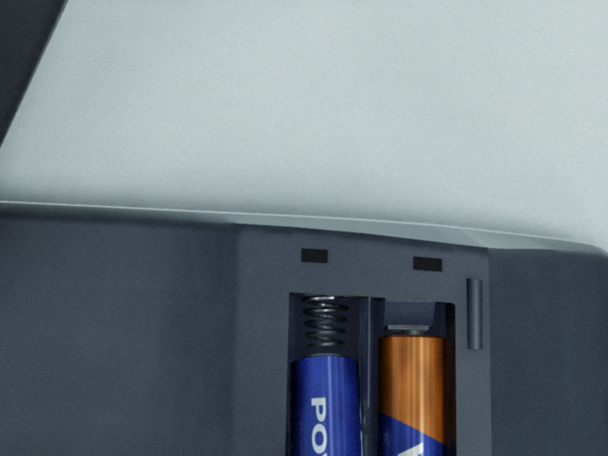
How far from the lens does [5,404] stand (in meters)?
0.123

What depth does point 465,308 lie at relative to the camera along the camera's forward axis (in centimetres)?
12.5

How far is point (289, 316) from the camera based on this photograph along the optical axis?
126 mm

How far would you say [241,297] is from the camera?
0.126 metres

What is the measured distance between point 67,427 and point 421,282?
54 mm

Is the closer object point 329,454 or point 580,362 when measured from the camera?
point 329,454

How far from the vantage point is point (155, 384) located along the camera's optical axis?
125 millimetres

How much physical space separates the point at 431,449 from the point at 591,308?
42 mm

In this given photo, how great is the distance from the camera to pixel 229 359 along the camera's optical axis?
124 millimetres

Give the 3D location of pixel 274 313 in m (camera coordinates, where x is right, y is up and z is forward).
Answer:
(-0.004, -0.012, 0.125)

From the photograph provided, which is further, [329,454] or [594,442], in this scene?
[594,442]

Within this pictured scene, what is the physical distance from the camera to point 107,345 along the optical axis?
126 millimetres

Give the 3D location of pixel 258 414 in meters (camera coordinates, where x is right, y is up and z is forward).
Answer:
(-0.006, -0.026, 0.123)

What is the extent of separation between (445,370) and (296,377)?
22 mm

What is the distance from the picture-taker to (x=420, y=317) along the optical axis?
0.128 meters

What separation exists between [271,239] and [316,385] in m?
0.022

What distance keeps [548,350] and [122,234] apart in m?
0.068

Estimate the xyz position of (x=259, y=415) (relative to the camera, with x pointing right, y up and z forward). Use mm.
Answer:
(-6, -26, 123)

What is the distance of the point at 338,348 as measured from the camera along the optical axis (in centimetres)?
13.5
